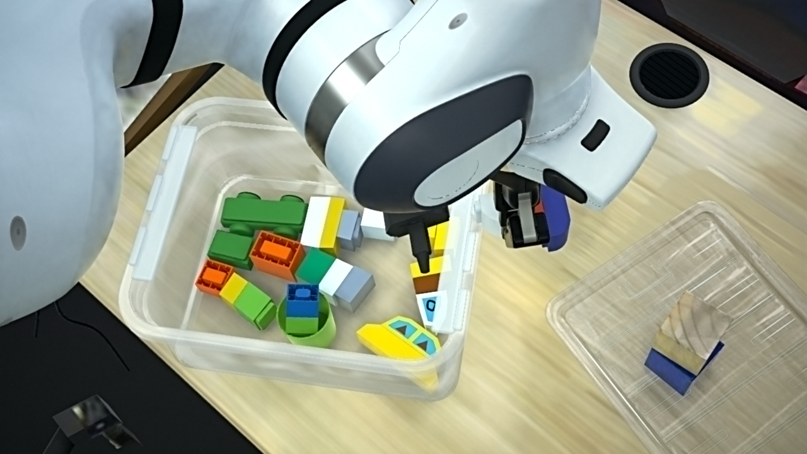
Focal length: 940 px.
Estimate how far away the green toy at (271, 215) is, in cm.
105.3
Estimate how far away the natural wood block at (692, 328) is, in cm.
92.6
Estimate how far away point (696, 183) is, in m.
1.043
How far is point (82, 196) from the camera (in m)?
0.337
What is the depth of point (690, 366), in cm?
88.2
